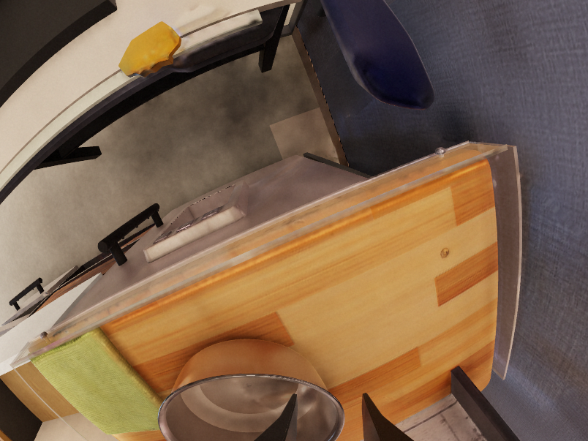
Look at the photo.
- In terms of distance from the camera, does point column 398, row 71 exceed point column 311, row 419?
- no
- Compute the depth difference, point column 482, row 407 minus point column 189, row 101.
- approx. -0.430 m
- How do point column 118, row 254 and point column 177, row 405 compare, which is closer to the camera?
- point column 177, row 405
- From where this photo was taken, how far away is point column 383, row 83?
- approx. 0.101 m
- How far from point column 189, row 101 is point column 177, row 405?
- approx. 0.622 m
